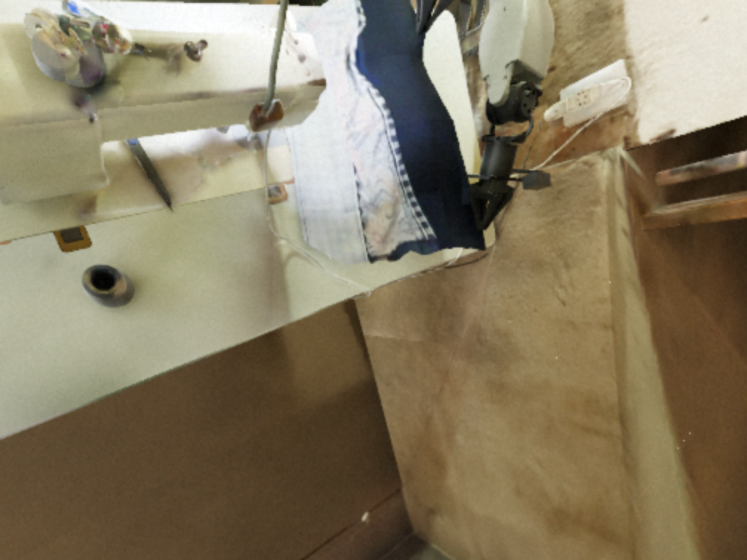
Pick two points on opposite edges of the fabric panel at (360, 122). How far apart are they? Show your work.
True size ≈ 31.1 cm
Opposite edges: (287, 133), (447, 110)
Apparent size = √((447 - 287)² + (133 - 110)²) = 162 px
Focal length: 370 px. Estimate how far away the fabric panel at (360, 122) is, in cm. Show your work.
Distance from the camera = focal length × true size / apparent size = 370 × 31.1 / 162 = 71.0 cm
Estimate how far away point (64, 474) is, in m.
1.209
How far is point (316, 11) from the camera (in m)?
0.682
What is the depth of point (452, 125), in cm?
72.6
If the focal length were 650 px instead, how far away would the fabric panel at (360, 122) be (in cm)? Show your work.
Distance from the camera = focal length × true size / apparent size = 650 × 31.1 / 162 = 124.8 cm
